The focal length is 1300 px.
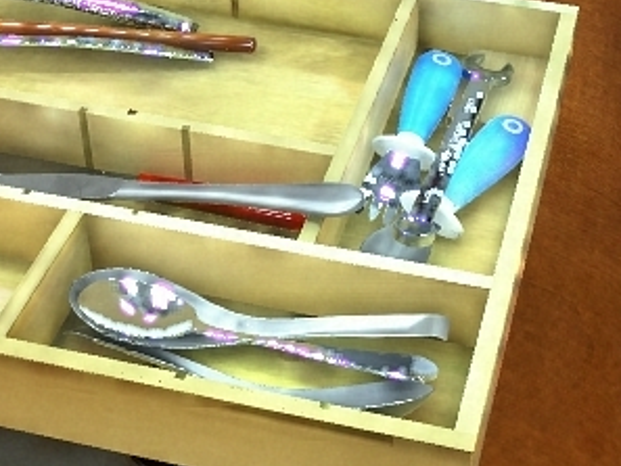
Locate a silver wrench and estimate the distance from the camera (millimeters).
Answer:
(471, 99), 637 millimeters

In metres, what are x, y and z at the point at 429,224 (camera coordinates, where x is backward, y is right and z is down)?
(-0.552, 0.051, -0.004)

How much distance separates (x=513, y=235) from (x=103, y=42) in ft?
0.845

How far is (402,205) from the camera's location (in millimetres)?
585

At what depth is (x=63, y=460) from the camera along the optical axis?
0.558 meters

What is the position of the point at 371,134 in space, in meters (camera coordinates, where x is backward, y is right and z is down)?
(-0.609, 0.029, -0.046)

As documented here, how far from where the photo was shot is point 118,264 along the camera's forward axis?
556mm

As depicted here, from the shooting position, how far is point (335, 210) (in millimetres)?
530

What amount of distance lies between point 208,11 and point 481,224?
0.223m

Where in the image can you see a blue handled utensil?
[398,151]

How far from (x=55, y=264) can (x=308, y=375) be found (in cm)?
11.0

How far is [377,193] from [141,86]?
0.148 meters

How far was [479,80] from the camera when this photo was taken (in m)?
0.653

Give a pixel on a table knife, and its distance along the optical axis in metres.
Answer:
[82,187], 0.577 metres

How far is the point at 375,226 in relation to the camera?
1.923 feet

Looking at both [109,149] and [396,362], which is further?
[109,149]

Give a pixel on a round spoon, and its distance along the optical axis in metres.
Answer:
(162,312), 0.537 metres

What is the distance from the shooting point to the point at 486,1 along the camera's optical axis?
0.666 m

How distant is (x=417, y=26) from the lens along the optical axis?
0.684 metres
